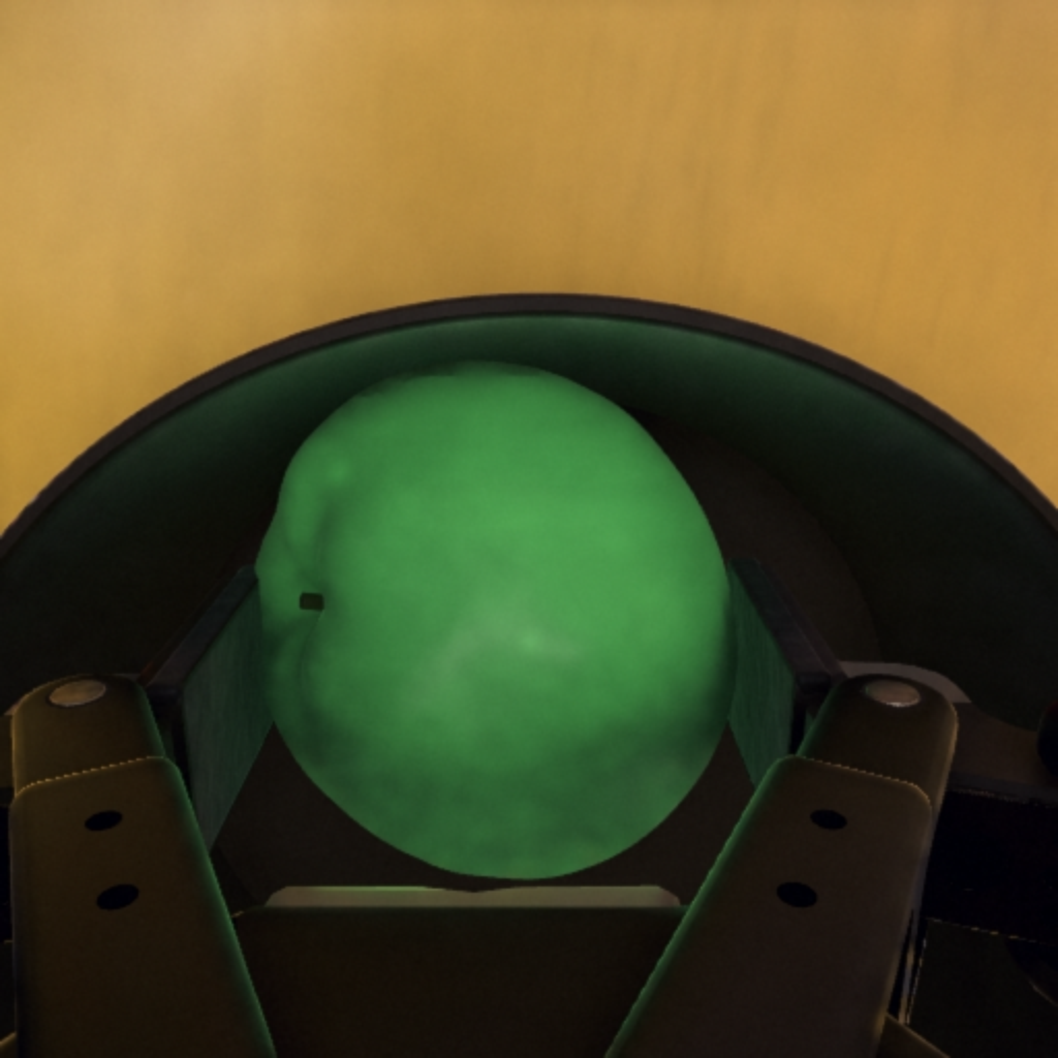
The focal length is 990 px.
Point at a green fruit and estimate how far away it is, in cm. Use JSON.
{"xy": [434, 676], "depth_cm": 10.7}
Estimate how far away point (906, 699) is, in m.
0.093
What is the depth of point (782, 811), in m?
0.069
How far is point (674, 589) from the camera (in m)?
0.115
